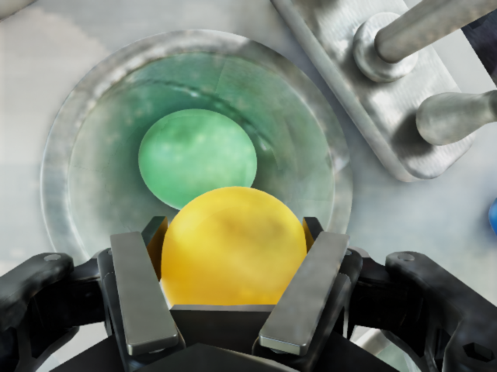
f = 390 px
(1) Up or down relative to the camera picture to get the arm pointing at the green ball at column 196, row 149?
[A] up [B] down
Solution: [A] up
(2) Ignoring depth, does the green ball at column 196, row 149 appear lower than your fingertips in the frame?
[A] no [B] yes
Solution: [A] no
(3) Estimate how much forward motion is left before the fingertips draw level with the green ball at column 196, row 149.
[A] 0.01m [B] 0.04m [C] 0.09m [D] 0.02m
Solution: [B] 0.04m
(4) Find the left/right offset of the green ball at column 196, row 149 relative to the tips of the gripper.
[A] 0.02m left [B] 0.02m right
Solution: [A] 0.02m left
